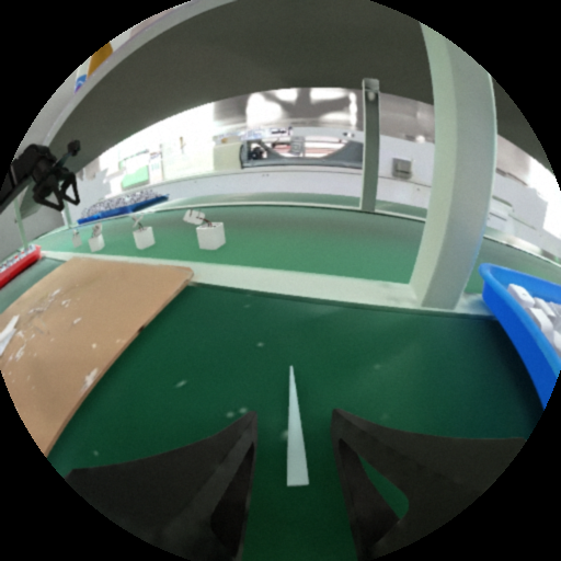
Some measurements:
is point (502, 312) behind point (304, 233) depth-wise
no

I'd like to know the distance between the brown cardboard board seen at (77, 299) and the white plug housing seen at (145, 238). In mm, please.
approximately 175 millimetres

Is it the white plug housing seen at (145, 238) or the brown cardboard board seen at (77, 299) that's farther from the camera?
the white plug housing

